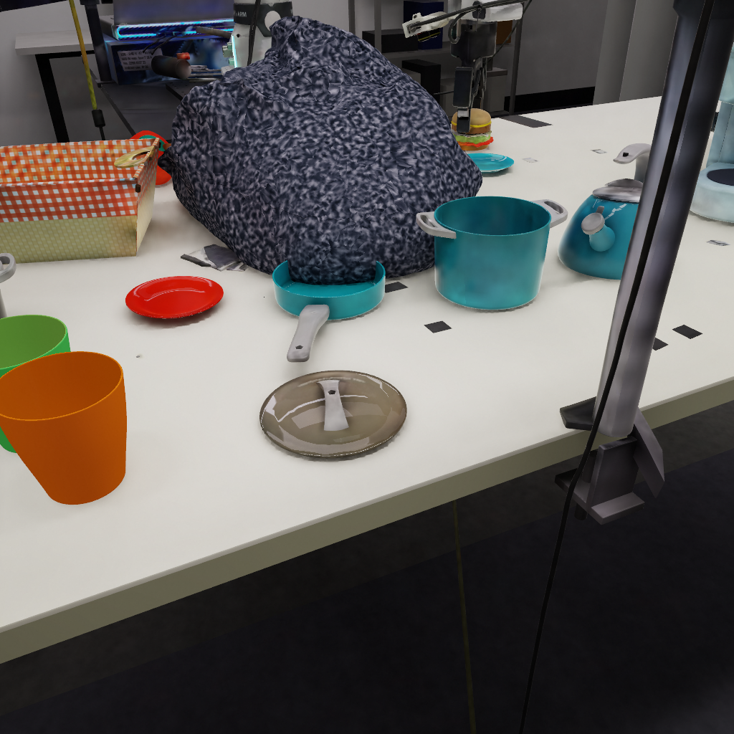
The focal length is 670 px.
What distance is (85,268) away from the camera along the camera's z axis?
770mm

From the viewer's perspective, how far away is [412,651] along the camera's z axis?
3.998 feet

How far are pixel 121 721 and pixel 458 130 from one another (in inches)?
44.93

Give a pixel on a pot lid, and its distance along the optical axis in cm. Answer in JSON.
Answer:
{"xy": [338, 427], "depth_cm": 48.7}

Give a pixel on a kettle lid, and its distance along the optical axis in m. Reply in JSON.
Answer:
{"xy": [625, 187], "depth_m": 0.710}

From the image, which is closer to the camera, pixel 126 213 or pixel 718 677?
pixel 126 213

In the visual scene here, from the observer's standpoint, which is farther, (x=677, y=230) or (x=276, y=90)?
(x=276, y=90)

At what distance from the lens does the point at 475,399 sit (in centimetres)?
53.2

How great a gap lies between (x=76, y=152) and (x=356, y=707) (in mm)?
960

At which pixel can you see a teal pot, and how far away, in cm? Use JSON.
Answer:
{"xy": [492, 263], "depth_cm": 62.7}

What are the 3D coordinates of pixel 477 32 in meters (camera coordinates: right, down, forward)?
(0.176, -0.531, 1.067)

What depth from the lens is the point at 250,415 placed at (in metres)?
0.520

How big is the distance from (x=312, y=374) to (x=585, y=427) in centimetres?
22.0

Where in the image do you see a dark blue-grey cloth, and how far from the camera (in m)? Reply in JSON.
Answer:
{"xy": [294, 163], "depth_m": 0.704}

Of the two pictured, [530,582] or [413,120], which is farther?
[530,582]

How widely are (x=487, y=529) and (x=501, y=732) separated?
45.1cm

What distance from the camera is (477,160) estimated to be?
3.605 feet

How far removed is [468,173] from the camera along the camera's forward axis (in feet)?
2.504

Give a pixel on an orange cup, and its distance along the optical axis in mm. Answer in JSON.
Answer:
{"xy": [81, 439], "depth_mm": 402}

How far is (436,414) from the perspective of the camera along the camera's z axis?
0.516 m

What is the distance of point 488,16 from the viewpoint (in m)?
1.010

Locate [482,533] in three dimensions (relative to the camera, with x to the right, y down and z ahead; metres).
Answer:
(0.250, 0.362, 1.459)

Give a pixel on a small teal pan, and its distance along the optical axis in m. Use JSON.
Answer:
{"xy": [309, 297], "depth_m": 0.633}
